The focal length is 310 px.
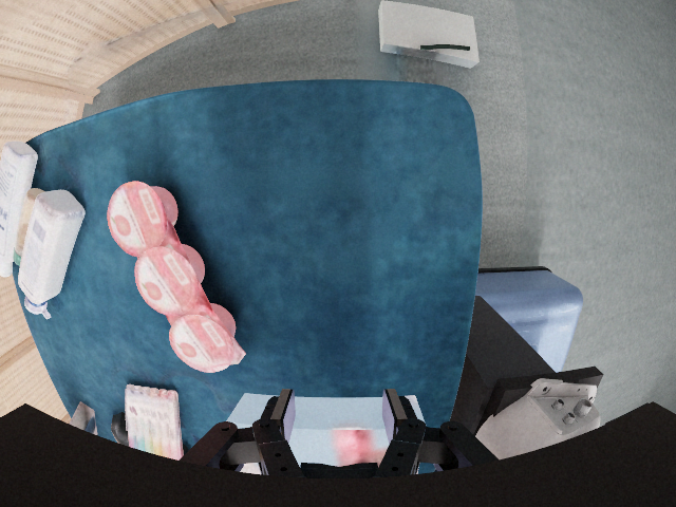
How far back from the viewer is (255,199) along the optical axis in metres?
0.291

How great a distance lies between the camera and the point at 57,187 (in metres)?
0.283

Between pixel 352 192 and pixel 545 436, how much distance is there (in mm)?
363

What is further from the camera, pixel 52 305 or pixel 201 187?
pixel 52 305

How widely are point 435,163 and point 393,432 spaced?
0.239 meters

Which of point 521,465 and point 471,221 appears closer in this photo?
point 521,465

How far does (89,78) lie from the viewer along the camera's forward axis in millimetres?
756

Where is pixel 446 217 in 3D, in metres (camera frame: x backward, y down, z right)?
(-0.294, -0.036, 0.108)

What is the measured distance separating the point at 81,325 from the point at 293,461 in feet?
1.414

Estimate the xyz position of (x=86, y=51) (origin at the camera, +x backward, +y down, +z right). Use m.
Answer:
(-0.598, -0.646, -0.805)

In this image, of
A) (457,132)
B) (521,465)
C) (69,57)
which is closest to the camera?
(521,465)

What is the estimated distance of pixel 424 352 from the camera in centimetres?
33.5

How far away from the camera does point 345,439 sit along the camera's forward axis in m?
0.160

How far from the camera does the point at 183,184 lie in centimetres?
28.6

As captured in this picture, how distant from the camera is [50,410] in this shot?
2.738ft

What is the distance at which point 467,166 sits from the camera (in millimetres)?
281

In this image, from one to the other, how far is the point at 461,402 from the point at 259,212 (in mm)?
413
